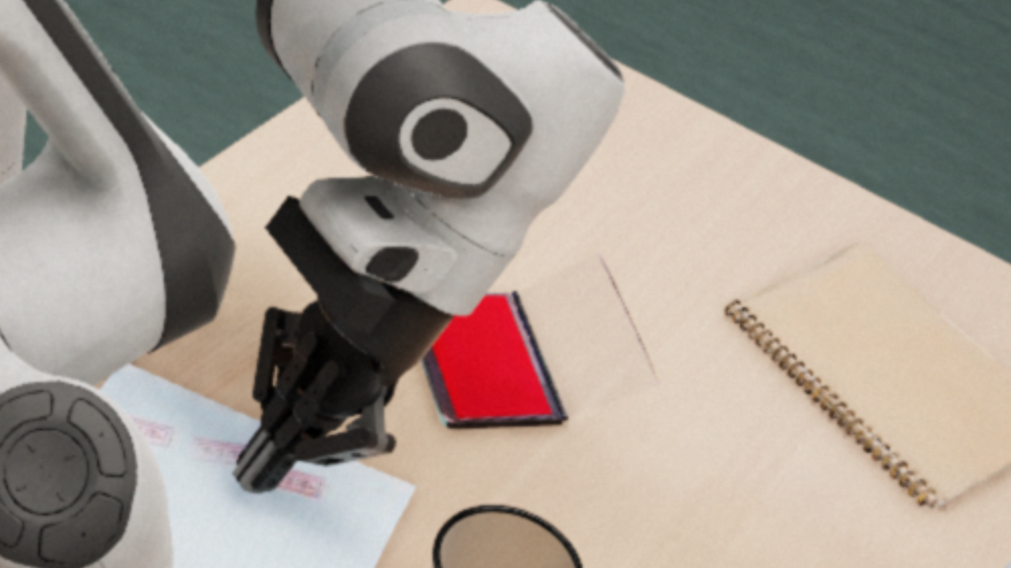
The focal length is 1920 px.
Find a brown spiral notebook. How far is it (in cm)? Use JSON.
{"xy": [977, 423], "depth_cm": 134.4}
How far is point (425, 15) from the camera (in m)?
1.056
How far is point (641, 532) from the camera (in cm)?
123.1
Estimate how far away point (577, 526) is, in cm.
122.7
